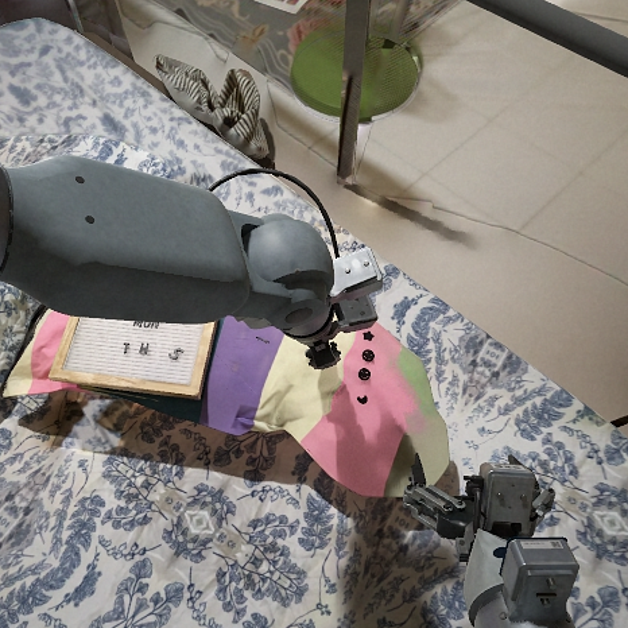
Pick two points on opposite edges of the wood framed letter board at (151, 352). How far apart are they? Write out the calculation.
Physical size: about 23.1 cm
Endpoints: (60, 341), (208, 360)
Size in the image = sqrt((208 - 60)^2 + (360 - 341)^2) = 149 px
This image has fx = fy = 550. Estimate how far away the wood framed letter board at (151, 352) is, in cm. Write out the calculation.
Distance = focal length * physical size / size in the image = 550 * 23.1 / 149 = 85.3 cm
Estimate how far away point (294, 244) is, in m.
0.473
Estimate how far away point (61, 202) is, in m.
0.343
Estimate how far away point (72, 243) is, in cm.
33.9
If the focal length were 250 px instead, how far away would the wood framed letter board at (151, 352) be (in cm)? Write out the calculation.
Distance = focal length * physical size / size in the image = 250 * 23.1 / 149 = 38.8 cm
